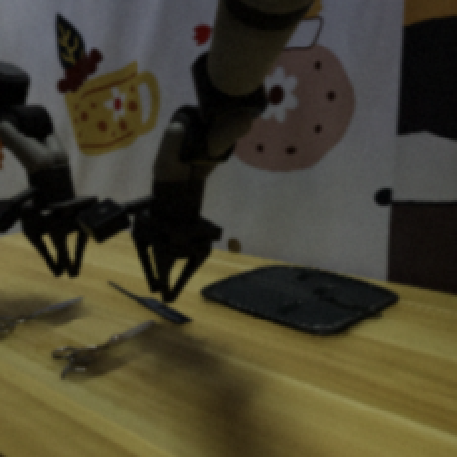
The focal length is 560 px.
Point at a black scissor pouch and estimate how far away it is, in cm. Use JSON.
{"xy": [293, 307], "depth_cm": 72.4}
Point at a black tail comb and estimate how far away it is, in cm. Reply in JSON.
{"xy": [163, 309], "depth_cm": 74.6}
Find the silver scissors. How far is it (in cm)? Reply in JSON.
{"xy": [121, 339], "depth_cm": 65.4}
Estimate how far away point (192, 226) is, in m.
0.599
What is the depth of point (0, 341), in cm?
67.5
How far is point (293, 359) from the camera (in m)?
0.604
